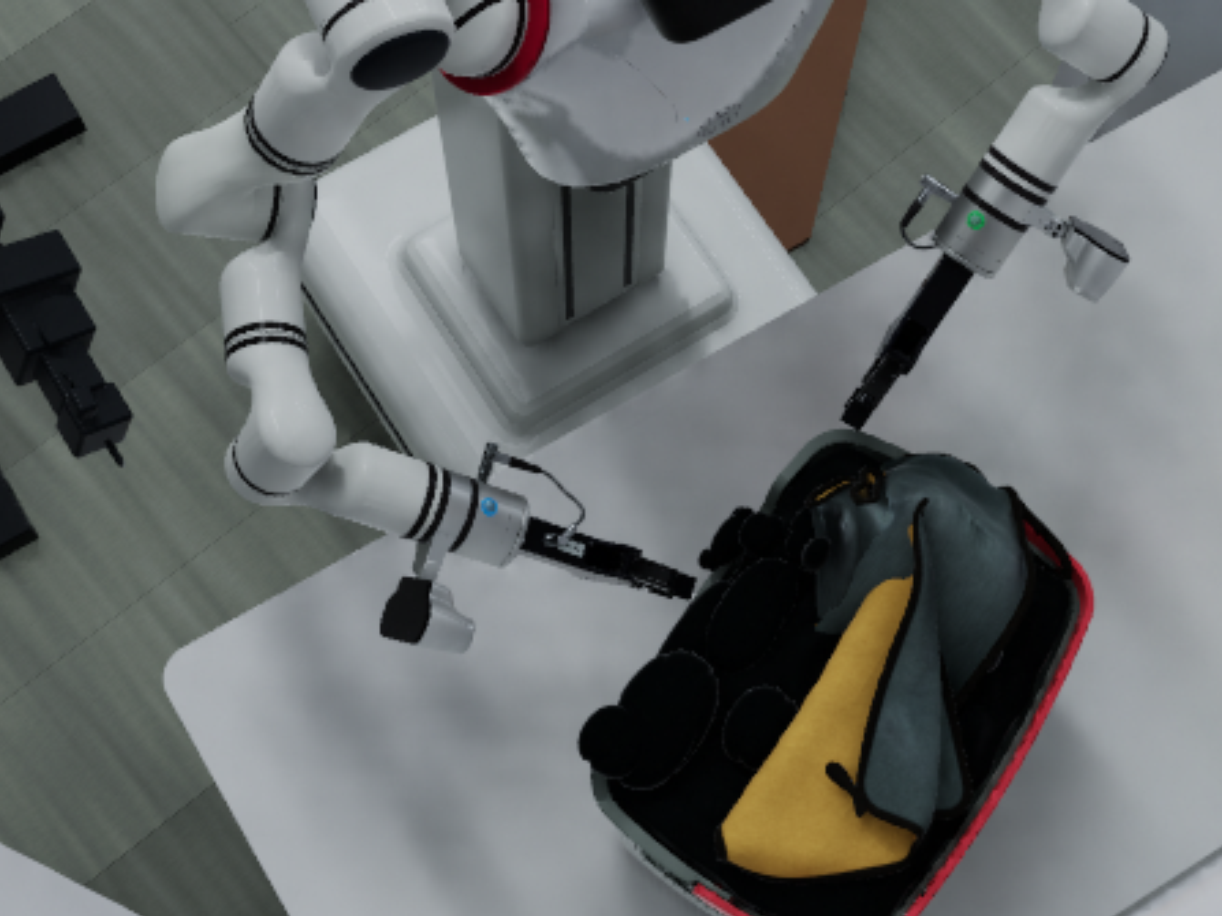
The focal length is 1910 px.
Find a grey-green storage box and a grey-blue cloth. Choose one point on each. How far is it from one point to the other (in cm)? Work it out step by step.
Grey-green storage box: pixel (725, 903), depth: about 138.8 cm
Grey-blue cloth: pixel (969, 591), depth: about 141.0 cm
Offset across the image: about 28.9 cm
Depth offset = 141.0 - 138.8 = 2.2 cm
Distance = sqrt(offset across the image^2 + depth offset^2) = sqrt(28.9^2 + 2.2^2) = 29.0 cm
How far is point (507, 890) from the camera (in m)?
1.582
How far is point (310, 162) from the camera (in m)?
1.322
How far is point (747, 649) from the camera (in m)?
1.435
